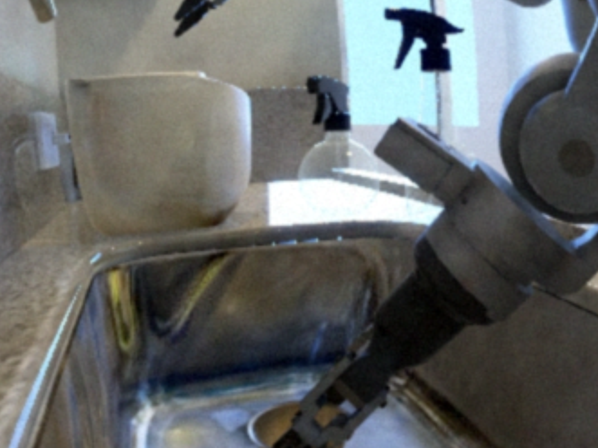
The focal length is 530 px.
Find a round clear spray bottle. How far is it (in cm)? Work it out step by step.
Pixel: (327, 181)
Opposite edges: (310, 149), (368, 207)
Span in pixels = √((368 − 310)² + (207 − 149)²) = 82 px
Physical span ≈ 9.4 cm
Depth = focal length × physical span / span in pixels = 530 × 9.4 / 82 = 60.8 cm
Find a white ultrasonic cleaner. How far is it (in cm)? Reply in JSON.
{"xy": [134, 147], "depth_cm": 50.3}
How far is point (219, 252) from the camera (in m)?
0.552
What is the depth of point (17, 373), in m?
0.234
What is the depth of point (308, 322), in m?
0.587
